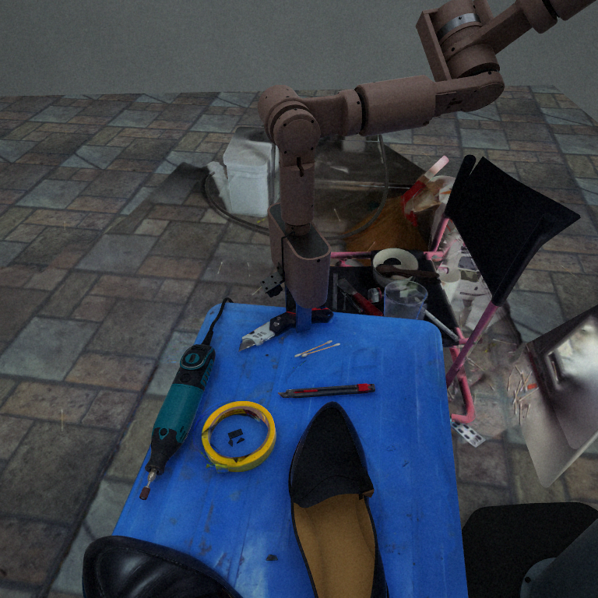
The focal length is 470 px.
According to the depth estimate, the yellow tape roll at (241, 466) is 61.2 centimetres from the camera.
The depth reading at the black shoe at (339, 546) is 52.5 centimetres.
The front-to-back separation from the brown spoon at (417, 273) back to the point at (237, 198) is 82.0 centimetres.
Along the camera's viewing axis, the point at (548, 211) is 82.6 centimetres out.
